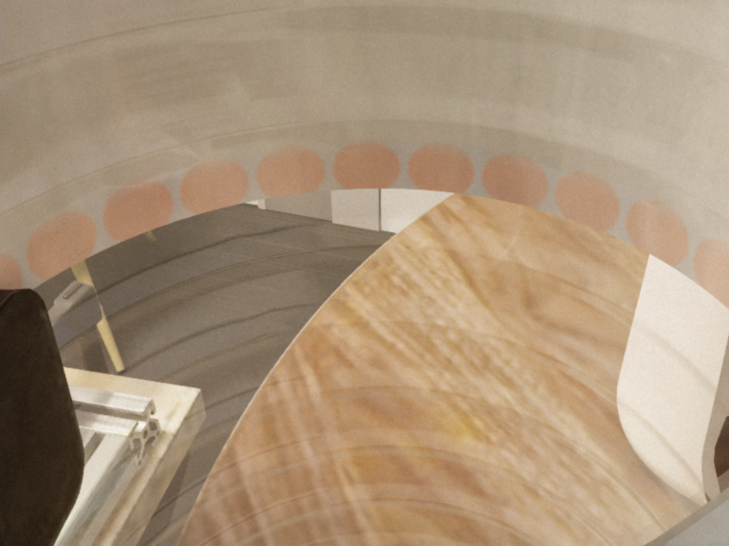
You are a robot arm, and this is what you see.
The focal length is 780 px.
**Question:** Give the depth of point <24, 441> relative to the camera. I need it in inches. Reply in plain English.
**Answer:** From where the picture was taken, point <24, 441> is about 2.5 inches away.

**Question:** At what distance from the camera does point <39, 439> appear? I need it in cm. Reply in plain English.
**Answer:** Along the camera's viewing axis, point <39, 439> is 6.6 centimeters out.

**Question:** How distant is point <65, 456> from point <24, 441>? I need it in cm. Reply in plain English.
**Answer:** Point <24, 441> and point <65, 456> sit about 0.8 centimeters from each other.

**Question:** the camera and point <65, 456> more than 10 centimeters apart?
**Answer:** No.

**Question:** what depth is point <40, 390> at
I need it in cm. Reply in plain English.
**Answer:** The estimated depth of point <40, 390> from the camera is 6.6 centimeters.

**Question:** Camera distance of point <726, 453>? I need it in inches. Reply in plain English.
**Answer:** From where the picture was taken, point <726, 453> is about 2.6 inches away.

